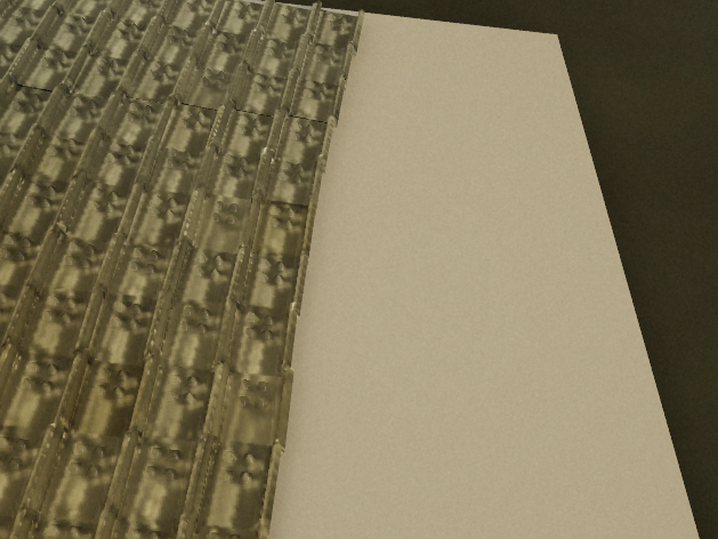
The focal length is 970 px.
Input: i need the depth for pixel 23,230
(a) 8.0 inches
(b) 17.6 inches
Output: a
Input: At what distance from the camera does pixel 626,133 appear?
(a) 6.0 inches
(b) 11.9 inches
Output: b
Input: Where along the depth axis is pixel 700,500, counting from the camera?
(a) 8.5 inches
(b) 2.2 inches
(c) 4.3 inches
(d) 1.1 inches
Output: a
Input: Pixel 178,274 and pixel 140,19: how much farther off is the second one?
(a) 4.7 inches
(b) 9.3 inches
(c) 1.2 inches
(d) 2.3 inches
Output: d
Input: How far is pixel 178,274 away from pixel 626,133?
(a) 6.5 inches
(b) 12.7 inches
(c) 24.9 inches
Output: a
